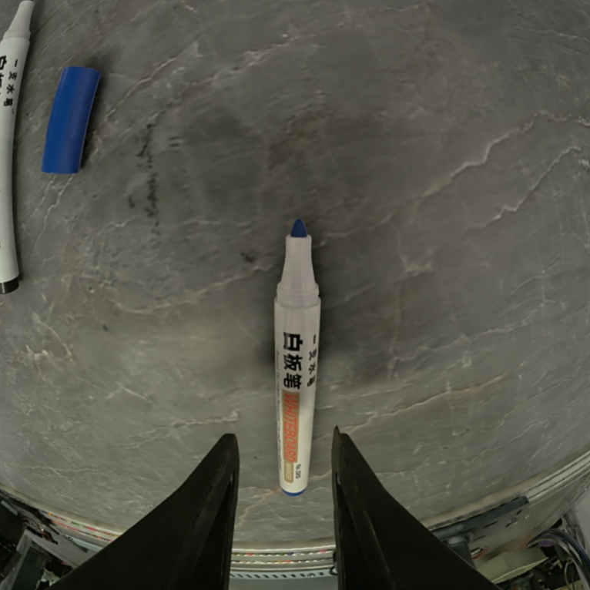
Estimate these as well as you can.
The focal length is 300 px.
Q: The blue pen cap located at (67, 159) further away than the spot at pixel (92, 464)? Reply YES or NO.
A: NO
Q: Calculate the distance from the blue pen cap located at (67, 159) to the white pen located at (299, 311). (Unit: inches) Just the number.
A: 3.4
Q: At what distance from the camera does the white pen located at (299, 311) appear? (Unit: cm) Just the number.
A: 8.1
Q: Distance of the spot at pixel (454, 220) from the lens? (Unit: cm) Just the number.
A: 8.5
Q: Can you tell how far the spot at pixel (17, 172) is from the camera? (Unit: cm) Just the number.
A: 7.3
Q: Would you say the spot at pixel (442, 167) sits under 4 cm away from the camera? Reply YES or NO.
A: NO
